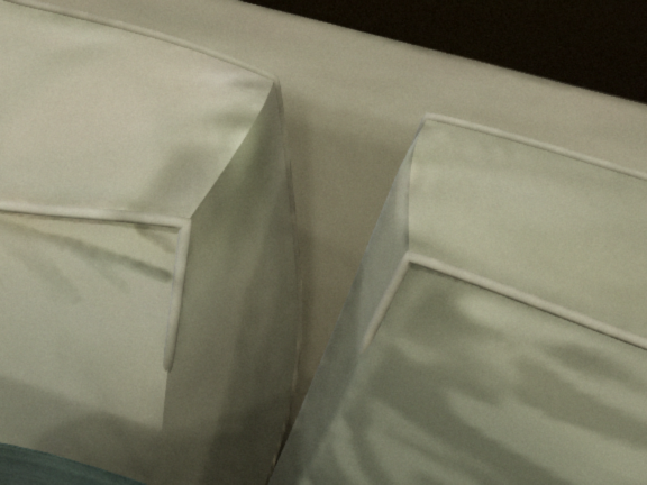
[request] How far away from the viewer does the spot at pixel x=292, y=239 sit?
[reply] approximately 44.2 centimeters
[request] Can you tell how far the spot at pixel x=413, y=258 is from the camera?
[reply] approximately 31.4 centimeters
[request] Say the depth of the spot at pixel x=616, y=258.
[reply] approximately 32.8 centimeters
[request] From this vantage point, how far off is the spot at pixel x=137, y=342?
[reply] approximately 33.1 centimeters
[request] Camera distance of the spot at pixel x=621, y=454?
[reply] approximately 33.7 centimeters
